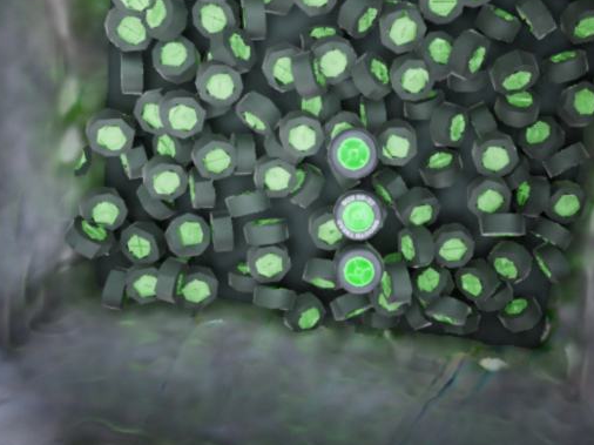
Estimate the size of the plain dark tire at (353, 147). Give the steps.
True span ≈ 5.0 cm
Opposite edges: (353, 127), (353, 178)
Span in pixels = 178 - 127 = 51 px
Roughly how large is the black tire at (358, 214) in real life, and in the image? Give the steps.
True span ≈ 5.1 cm
Opposite edges: (358, 190), (358, 240)
Span in pixels = 240 - 190 = 50 px
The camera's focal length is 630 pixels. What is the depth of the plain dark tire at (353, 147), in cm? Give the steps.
Depth = focal length * true span / span in pixels = 630 * 5.0 / 51 = 61.8 cm
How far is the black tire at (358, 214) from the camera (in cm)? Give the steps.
Depth = focal length * true span / span in pixels = 630 * 5.1 / 50 = 64.3 cm
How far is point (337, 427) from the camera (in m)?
0.560
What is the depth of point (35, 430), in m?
0.473
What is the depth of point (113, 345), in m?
0.630
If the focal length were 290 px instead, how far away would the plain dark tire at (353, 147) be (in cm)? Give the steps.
Depth = focal length * true span / span in pixels = 290 * 5.0 / 51 = 28.4 cm
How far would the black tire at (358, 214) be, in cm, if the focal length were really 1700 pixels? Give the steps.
Depth = focal length * true span / span in pixels = 1700 * 5.1 / 50 = 173.4 cm
